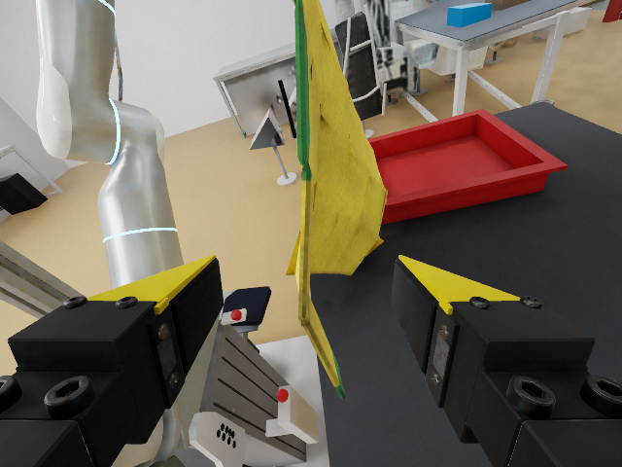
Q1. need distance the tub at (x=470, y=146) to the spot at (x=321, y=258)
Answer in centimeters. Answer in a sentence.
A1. The direct distance between the tub at (x=470, y=146) and the spot at (x=321, y=258) works out to 57.0 cm.

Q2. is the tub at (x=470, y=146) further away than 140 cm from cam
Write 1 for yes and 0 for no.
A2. 0

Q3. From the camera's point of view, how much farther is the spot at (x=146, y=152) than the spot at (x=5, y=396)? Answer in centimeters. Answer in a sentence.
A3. The spot at (x=146, y=152) sits deeper in the scene than the spot at (x=5, y=396), by 47.5 cm.

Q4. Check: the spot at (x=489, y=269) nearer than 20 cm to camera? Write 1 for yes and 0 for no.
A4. 0

